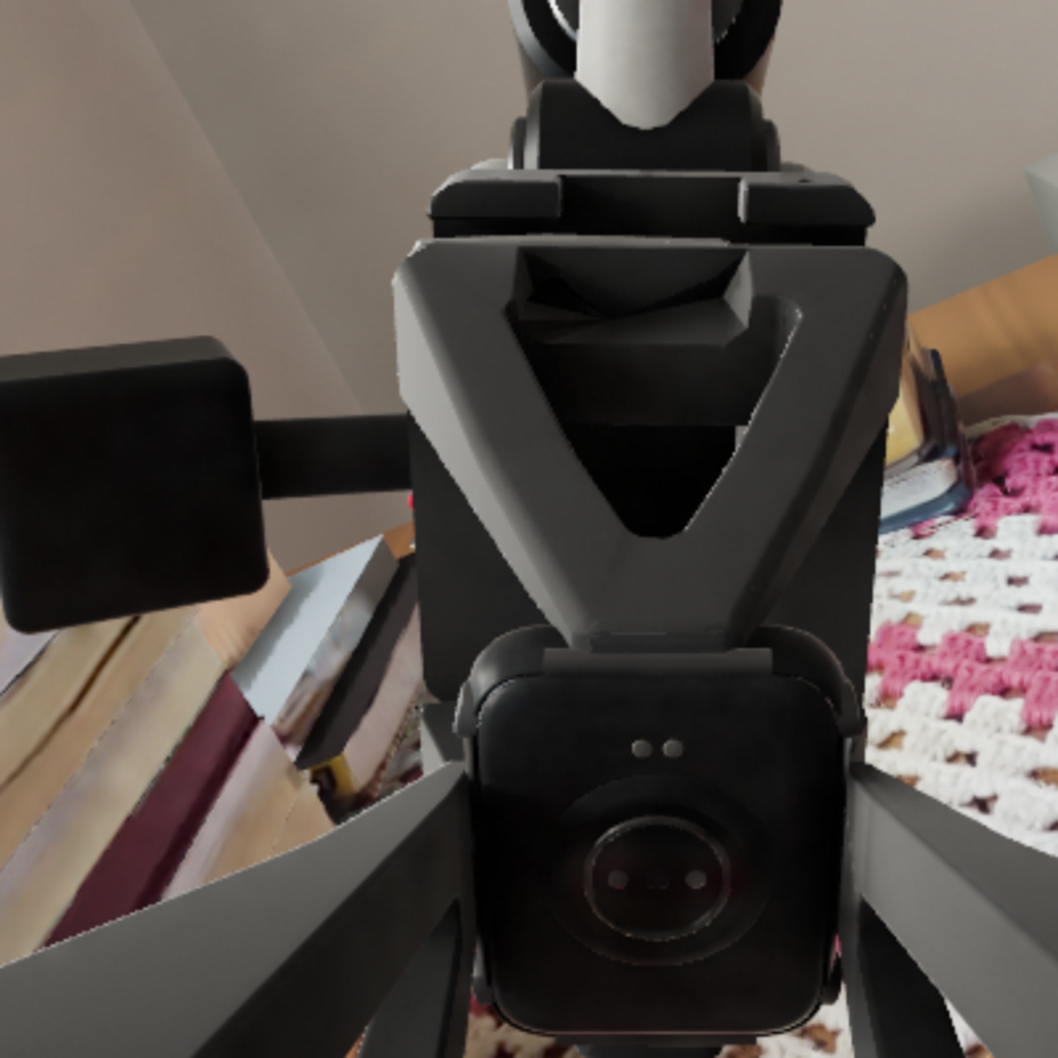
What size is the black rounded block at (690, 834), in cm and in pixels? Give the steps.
True size: about 3.5 cm
Edge pixels: (471, 834), (843, 834)
Size in the image = 843 - 471 = 372 px
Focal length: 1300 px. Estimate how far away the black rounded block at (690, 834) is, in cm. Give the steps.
Depth = focal length * true size / size in the image = 1300 * 3.5 / 372 = 12.2 cm
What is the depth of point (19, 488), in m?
0.198
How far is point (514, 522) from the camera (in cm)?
12.9
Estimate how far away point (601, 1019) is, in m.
0.128
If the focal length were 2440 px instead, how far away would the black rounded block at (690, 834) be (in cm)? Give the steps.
Depth = focal length * true size / size in the image = 2440 * 3.5 / 372 = 23.0 cm
